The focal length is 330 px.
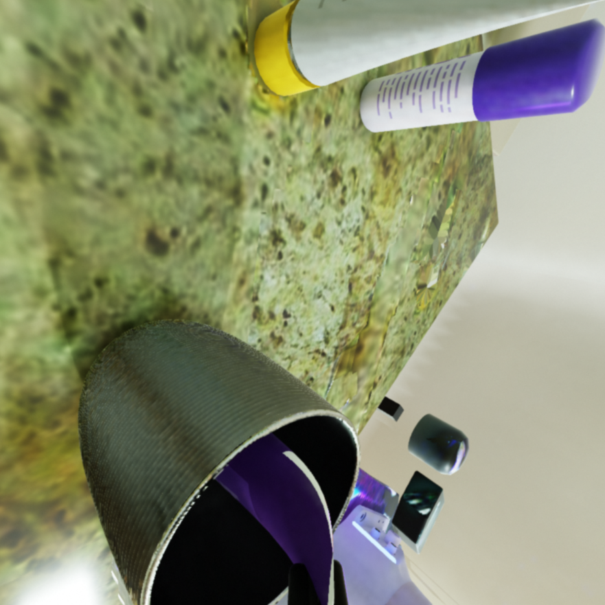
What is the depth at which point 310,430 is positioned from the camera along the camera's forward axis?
14.3 cm

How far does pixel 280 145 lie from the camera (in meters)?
0.191

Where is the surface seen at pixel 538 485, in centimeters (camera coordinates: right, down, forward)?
(92.5, 72.3, 126.8)

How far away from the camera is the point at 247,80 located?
0.555 feet

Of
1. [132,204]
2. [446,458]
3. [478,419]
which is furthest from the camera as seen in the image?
[478,419]

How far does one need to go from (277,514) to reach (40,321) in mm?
125

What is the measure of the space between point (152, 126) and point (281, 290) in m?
0.112

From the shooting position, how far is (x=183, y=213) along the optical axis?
16.4 centimetres

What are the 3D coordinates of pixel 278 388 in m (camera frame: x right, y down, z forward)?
(-0.008, 0.027, 0.101)

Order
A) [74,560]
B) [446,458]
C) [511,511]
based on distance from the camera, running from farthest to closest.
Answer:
[511,511], [446,458], [74,560]

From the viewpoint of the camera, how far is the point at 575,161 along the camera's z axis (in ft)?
4.236

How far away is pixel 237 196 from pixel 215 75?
53mm

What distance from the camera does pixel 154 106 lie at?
5.73 inches

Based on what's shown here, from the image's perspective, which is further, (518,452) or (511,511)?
(518,452)

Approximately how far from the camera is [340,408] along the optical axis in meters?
0.305

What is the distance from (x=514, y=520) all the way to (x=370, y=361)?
4.674 feet

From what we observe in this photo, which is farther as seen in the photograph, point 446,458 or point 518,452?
point 518,452

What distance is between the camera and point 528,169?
1423mm

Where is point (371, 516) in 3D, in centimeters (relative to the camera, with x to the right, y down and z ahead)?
(11.6, 35.9, 53.5)

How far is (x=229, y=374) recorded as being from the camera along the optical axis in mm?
104

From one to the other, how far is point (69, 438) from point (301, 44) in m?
0.207

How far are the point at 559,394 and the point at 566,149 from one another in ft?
3.243

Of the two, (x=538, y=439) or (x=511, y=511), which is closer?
(x=511, y=511)
